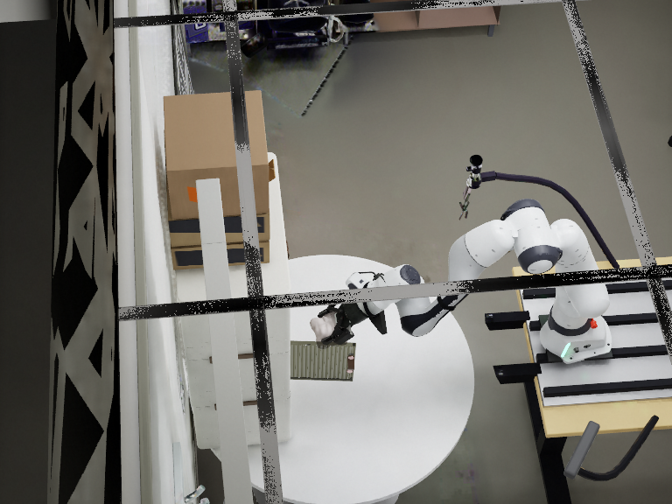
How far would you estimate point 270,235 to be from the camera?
3.402 m

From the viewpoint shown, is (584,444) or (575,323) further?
(575,323)

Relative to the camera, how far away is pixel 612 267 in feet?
13.954

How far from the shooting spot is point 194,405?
12.195 feet

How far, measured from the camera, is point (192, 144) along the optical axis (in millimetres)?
3063

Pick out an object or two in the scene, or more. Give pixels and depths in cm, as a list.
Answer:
- white cloth (319,329): 370.8 cm
- brown cardboard box (179,262): 330.1 cm

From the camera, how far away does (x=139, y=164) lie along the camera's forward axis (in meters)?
2.453

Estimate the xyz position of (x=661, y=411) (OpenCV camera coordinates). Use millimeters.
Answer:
(999, 489, 3945)

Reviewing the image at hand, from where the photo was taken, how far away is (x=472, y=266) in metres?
3.509

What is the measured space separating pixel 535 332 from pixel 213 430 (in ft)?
3.496

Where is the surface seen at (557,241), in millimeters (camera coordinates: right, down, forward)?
(604, -30, 3503)

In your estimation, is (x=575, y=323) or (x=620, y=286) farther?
(x=620, y=286)

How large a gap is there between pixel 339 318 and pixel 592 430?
0.776m

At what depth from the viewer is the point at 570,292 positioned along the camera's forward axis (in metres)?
3.692

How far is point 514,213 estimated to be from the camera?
3.516m

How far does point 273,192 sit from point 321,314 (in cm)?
45.6

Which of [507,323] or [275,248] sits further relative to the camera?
[507,323]

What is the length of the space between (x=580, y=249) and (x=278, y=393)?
950 millimetres
